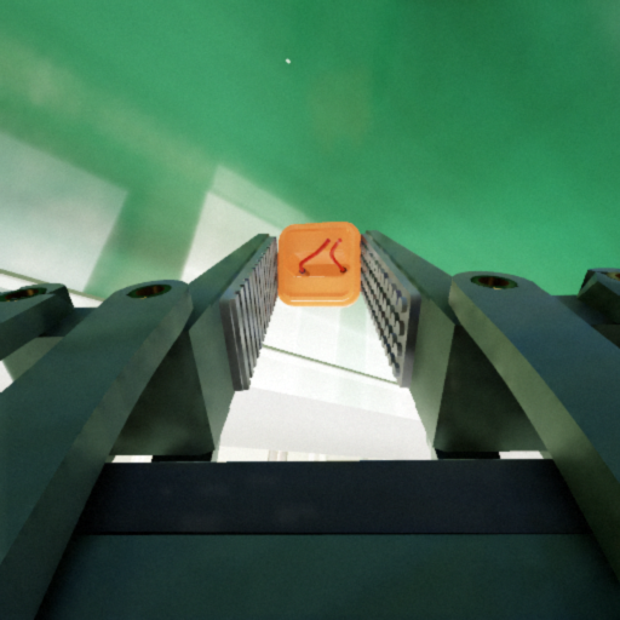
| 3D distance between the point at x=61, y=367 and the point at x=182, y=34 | 12.4 centimetres |
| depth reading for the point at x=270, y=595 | 1.5 centimetres |
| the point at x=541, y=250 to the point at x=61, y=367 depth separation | 15.5 centimetres |
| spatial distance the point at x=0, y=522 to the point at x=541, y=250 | 23.3 centimetres |
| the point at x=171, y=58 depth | 10.7 centimetres |
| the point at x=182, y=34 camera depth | 10.0 centimetres |
